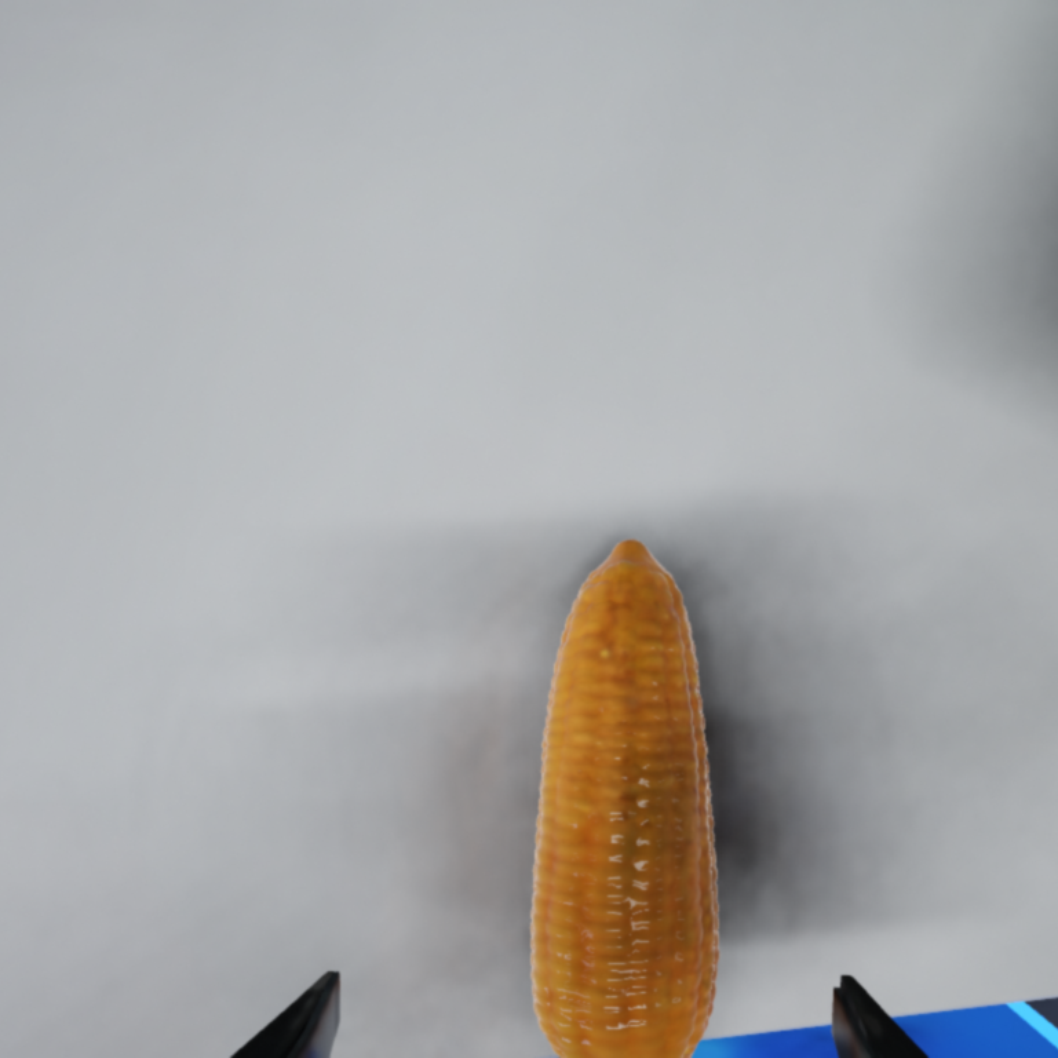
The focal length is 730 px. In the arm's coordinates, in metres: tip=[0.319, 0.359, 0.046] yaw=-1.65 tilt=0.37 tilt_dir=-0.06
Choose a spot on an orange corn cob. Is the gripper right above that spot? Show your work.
Orange corn cob: pixel (639, 679)
Where the gripper would land: (599, 918)
Offset right in the picture: about 0.010 m
Offset up in the picture: about 0.054 m
Picture right, in the arm's axes = (cos(yaw), sin(yaw)) = (cos(-1.65), sin(-1.65)) = (-0.079, -0.997)
Picture up, in the arm's axes = (-sin(yaw), cos(yaw)) = (0.997, -0.079)
Move = offset right * picture right + offset up * picture up = 0.010 * (-0.079, -0.997) + 0.054 * (0.997, -0.079) = (0.053, -0.014) m
New position = tip + move = (0.319, 0.359) + (0.053, -0.014) = (0.372, 0.345) m
Distance to move = sqrt(0.053^2 + (-0.014)^2) = 0.055 m
Lined up (within 0.02 m)? 0.055 >= 0.02, so no
